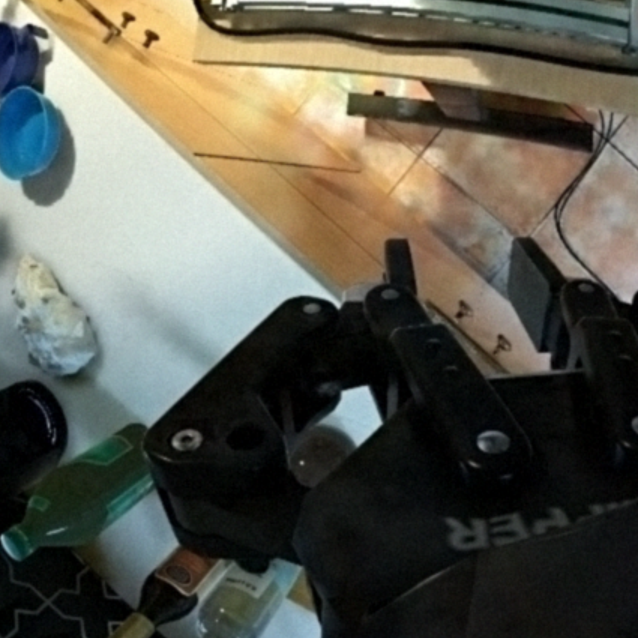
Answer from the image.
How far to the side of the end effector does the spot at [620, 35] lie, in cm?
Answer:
For the spot at [620, 35]: 24.1 centimeters to the right.
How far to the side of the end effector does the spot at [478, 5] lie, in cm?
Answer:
For the spot at [478, 5]: 9.5 centimeters to the right.
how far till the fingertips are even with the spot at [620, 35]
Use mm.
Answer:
Around 365 millimeters forward.
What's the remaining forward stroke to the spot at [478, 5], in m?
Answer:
That'd be 0.410 meters.
